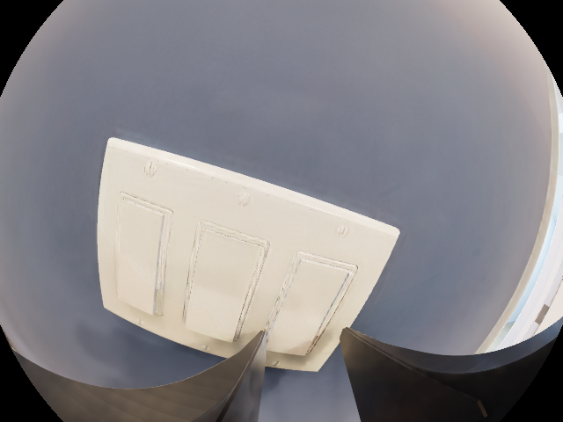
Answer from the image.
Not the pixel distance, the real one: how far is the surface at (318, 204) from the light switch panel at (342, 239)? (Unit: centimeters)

The actual distance between the surface at (318, 204) and the light switch panel at (342, 239) is close to 2.0 cm.

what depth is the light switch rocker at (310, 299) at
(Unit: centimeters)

The light switch rocker at (310, 299) has a depth from the camera of 9.8 cm.

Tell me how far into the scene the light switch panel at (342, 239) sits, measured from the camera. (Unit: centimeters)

Along the camera's viewing axis, the light switch panel at (342, 239) is 9.3 cm out.

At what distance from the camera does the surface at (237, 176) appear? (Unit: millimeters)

The surface at (237, 176) has a depth from the camera of 87 mm.

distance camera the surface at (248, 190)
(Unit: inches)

From the viewpoint of this photo, the surface at (248, 190) is 3.4 in away.

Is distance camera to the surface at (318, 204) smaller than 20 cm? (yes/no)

Yes.

